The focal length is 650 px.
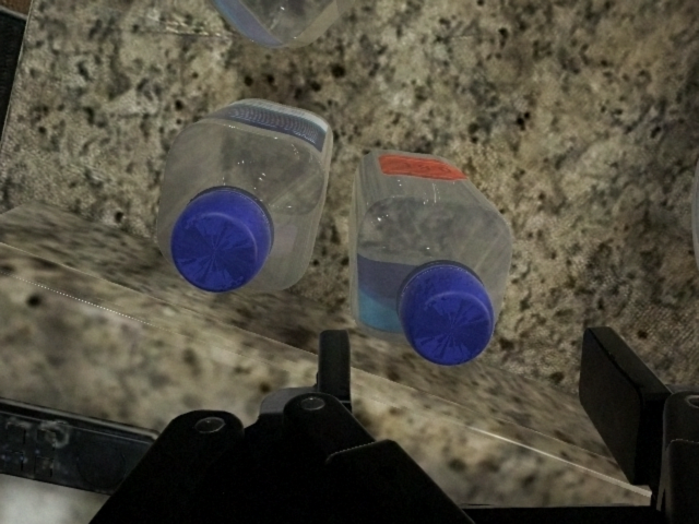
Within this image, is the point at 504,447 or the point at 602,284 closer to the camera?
the point at 504,447

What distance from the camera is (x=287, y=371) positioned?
28.8cm

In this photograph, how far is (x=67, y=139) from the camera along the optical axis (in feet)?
1.21

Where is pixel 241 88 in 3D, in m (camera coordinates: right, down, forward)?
(-0.060, -0.096, 0.360)

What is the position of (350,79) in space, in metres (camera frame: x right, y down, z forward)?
(0.000, -0.101, 0.358)

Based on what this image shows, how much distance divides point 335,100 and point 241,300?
123mm

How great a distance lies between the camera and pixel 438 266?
22.0 cm

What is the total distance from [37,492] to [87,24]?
24.1 cm

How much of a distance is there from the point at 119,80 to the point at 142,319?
0.15m

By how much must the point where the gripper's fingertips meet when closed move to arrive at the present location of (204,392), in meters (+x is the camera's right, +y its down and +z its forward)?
(-0.094, 0.033, 0.117)

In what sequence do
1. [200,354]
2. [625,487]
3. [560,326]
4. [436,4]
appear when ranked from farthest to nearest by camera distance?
1. [560,326]
2. [436,4]
3. [625,487]
4. [200,354]

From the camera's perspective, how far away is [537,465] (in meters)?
0.30

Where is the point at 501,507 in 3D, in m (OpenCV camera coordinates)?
(0.023, 0.037, 0.099)

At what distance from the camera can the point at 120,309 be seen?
0.918 feet

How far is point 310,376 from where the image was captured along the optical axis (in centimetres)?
29.0

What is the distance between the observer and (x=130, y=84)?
359 mm

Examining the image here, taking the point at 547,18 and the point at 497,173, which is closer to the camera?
the point at 547,18

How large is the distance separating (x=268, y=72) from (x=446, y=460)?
0.22 metres

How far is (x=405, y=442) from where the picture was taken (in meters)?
0.30

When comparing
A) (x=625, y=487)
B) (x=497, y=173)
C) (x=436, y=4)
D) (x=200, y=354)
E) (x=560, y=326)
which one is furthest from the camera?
(x=560, y=326)

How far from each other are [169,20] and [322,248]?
152 mm

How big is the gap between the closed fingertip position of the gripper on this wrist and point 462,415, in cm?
14.0

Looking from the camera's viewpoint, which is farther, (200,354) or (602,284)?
(602,284)

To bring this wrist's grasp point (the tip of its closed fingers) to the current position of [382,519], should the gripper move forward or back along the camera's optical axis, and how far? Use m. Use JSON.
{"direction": "back", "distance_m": 0.088}

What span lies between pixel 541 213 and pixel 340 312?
134mm

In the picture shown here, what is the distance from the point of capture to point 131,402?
0.954 ft

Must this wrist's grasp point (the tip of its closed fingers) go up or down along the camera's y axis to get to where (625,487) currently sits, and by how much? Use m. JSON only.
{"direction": "down", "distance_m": 0.082}
